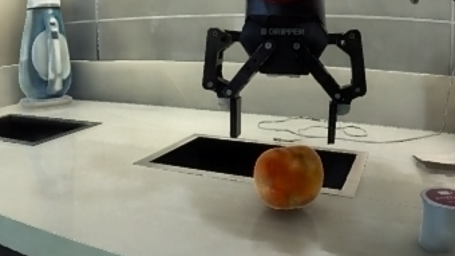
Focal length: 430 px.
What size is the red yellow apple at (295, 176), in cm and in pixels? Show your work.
True span ≈ 6.7 cm
Endpoints: (254, 181), (323, 173)
Apparent span = √((323 - 254)² + (181 - 173)²) = 69 px
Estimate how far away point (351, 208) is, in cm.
41.0
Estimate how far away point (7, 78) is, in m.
1.05
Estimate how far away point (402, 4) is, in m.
0.69
